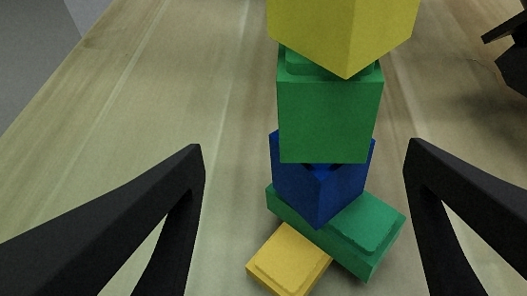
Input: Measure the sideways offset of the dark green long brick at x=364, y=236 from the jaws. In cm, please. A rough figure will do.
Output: The left-right offset of the dark green long brick at x=364, y=236 with respect to the end effector is 3 cm right.
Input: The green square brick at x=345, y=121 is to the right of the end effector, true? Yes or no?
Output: Yes.
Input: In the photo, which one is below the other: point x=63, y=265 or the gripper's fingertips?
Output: In the photo, point x=63, y=265 is below the gripper's fingertips.
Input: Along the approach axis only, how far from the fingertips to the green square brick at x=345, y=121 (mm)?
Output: Looking down the gripper's axis, the fingertips are behind the green square brick at x=345, y=121 by 7 mm.
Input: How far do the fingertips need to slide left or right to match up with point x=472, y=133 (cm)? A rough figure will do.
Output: Taken left-right from the claw, point x=472, y=133 is located 13 cm right.
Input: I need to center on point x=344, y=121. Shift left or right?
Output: In this image, point x=344, y=121 sits on the gripper's right.
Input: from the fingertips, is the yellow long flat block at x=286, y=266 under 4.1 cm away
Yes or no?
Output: No.
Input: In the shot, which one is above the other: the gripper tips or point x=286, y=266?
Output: In the shot, the gripper tips are above point x=286, y=266.
